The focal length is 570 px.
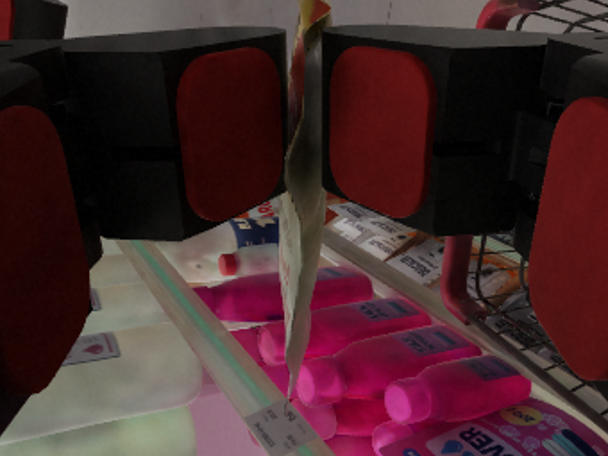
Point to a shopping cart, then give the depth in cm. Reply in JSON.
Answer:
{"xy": [514, 6], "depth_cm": 53.4}

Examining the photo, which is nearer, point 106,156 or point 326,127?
point 106,156

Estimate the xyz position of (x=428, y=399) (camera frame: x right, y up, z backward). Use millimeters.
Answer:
(119, -164, -531)

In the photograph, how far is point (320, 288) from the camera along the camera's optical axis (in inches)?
30.70

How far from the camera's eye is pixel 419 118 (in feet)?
0.366

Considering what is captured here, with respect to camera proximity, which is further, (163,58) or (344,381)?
(344,381)

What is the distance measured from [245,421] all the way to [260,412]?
0.044 ft

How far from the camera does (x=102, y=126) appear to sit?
0.366 feet

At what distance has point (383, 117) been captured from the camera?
0.119 m

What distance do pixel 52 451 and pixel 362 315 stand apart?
365 mm

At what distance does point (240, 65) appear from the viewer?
4.66 inches

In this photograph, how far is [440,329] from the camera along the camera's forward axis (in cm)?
67.8

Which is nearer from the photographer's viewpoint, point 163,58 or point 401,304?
point 163,58

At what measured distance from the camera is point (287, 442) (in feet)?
1.323

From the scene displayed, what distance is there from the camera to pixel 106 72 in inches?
4.21

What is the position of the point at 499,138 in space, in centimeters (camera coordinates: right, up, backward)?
(3.9, 1.7, -11.3)

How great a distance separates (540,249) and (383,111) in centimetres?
4.7

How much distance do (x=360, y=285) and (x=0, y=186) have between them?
0.762m
